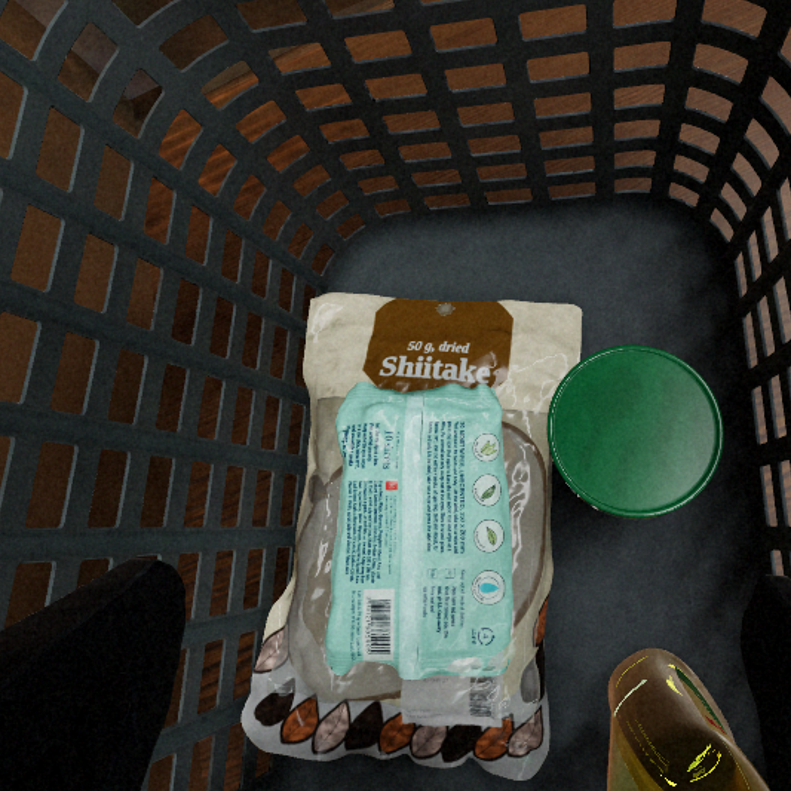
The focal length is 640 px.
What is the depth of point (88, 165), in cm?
22.5
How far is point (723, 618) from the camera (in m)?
0.299
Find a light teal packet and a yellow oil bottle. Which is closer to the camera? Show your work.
Light teal packet: pixel (434, 469), depth ≈ 28.9 cm
Yellow oil bottle: pixel (649, 717), depth ≈ 20.7 cm
Comparison: 20.7 < 28.9
Closer: yellow oil bottle
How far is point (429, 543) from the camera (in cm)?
28.6
